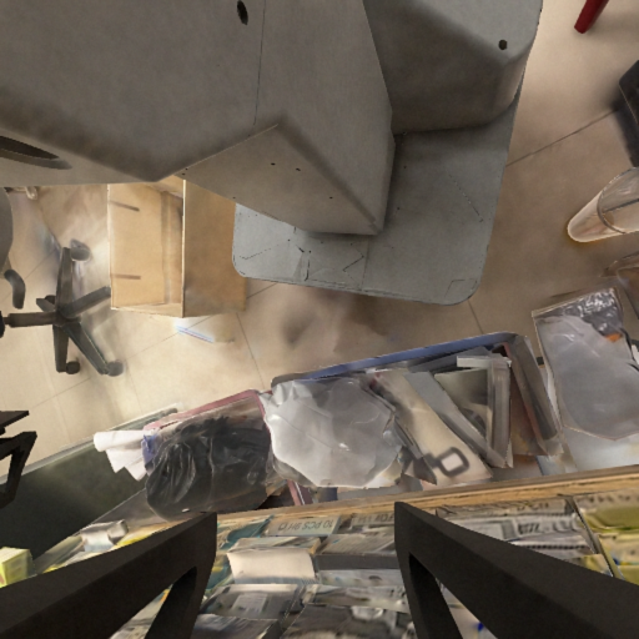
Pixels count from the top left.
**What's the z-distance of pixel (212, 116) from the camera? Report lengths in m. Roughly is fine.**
0.12m.

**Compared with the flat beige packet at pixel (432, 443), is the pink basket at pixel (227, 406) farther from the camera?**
Yes.

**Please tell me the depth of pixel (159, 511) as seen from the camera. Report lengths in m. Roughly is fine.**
0.50m.

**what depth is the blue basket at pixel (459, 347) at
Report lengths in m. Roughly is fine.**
0.42m.

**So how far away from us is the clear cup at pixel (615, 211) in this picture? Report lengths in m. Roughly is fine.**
0.43m.

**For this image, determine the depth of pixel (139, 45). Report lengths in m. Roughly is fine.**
0.09m.

